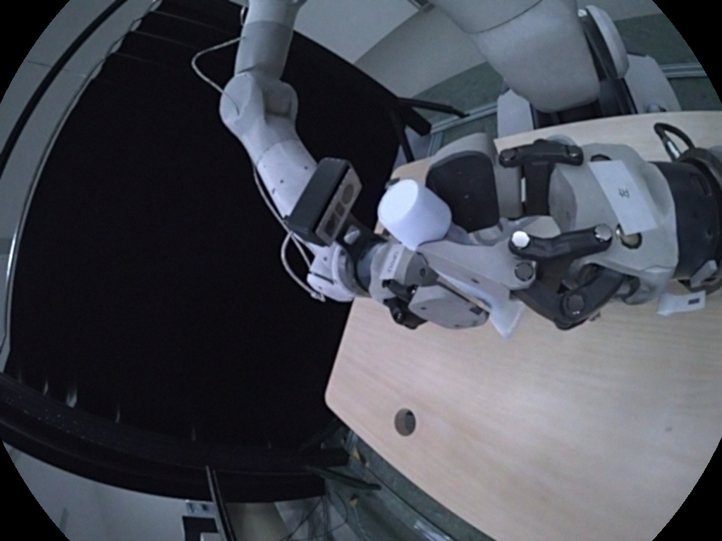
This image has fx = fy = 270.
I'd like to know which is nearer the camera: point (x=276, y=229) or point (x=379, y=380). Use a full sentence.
Of point (x=276, y=229) and point (x=379, y=380), the one in front from the camera's view is point (x=379, y=380).

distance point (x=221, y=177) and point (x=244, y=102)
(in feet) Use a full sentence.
The estimated distance from point (x=244, y=102) to point (x=221, y=177) is 3.6ft.

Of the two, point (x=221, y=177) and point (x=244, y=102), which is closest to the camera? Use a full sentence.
In the depth comparison of point (x=221, y=177) and point (x=244, y=102), the closer one is point (x=244, y=102).

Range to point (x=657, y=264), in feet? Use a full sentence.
The estimated depth of point (x=657, y=264) from the camera is 0.2ft.

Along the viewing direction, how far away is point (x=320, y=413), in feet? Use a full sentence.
The image puts point (x=320, y=413) at a depth of 4.8ft.

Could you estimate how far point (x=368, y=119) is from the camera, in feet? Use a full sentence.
Looking through the camera, point (x=368, y=119) is about 5.6ft away.

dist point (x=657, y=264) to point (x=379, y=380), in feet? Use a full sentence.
A straight line from point (x=657, y=264) to point (x=379, y=380) would be 1.6ft long.

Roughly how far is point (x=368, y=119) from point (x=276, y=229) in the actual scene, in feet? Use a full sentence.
The distance of point (x=368, y=119) from point (x=276, y=229) is about 3.3ft.

